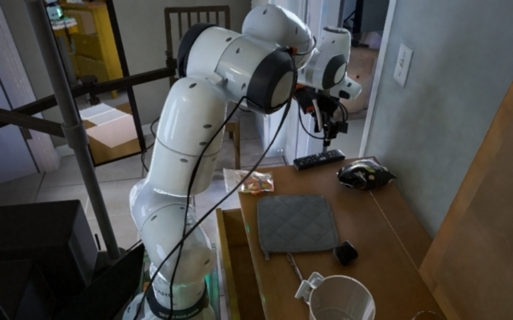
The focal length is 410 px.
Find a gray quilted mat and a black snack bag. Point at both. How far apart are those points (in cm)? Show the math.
Gray quilted mat: pixel (277, 214), depth ≈ 114.5 cm
Black snack bag: pixel (367, 179), depth ≈ 123.2 cm
Gap across the image ≈ 29.2 cm
Depth gap = 123.2 - 114.5 = 8.7 cm
Straight-line distance = sqrt(gap across the image^2 + depth gap^2) = sqrt(29.2^2 + 8.7^2) = 30.5 cm
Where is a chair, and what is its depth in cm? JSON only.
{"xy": [190, 9], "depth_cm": 233.5}
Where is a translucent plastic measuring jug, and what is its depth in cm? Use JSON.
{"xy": [346, 299], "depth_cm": 87.6}
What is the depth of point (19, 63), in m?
2.256
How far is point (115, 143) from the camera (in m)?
2.715
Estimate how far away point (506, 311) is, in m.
0.737
